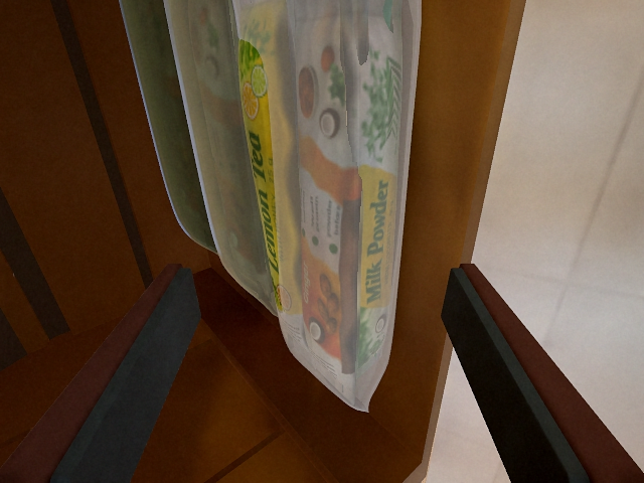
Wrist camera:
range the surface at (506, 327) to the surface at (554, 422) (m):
0.023
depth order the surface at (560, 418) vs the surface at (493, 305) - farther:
surface at (493, 305)
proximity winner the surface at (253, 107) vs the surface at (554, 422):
surface at (554, 422)
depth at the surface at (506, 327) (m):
0.083
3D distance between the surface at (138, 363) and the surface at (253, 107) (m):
0.129
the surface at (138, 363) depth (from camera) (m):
0.076
